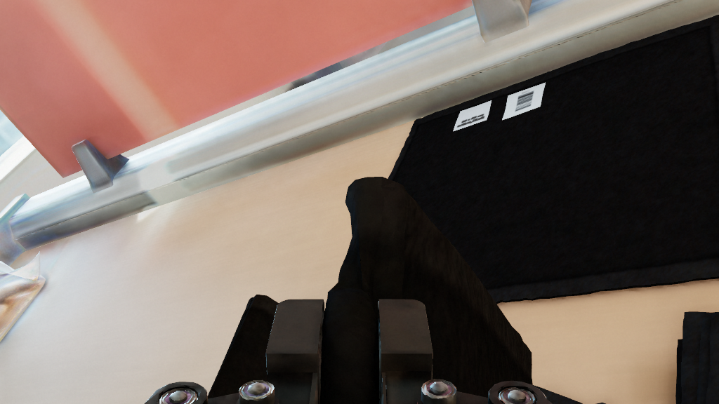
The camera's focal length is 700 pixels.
If you stretched a string from pixel (494, 121) straight to pixel (262, 393), how long would it be in metres? Roughly is fine. Answer in JSON. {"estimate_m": 0.61}
Measure the straight-line distance from pixel (362, 114) to pixel (119, 180). Measure in metres. Roughly is fine. Answer in JSON. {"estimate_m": 0.44}
Report the depth value at pixel (362, 114). Measure in metres. Roughly is fine. Answer in JSON. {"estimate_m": 0.82}
